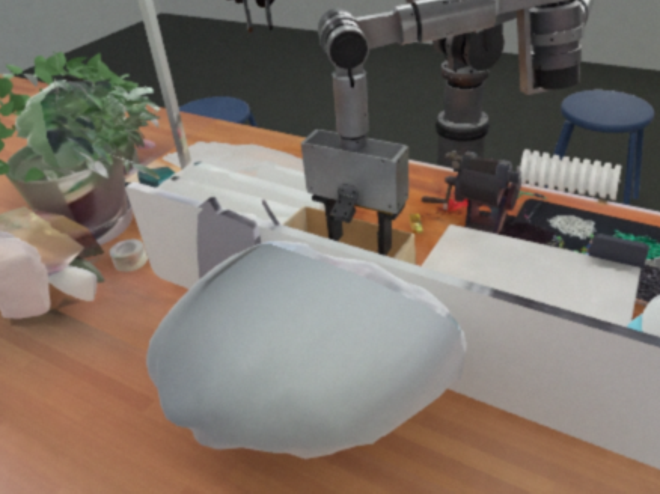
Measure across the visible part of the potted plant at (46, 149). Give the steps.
True span: about 31.9 cm
Edge pixels: (27, 204), (79, 57)
Apparent span = sqrt((79 - 27)^2 + (204 - 57)^2) = 156 px
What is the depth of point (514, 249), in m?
0.95
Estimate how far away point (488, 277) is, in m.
0.90
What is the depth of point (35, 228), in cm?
109.3
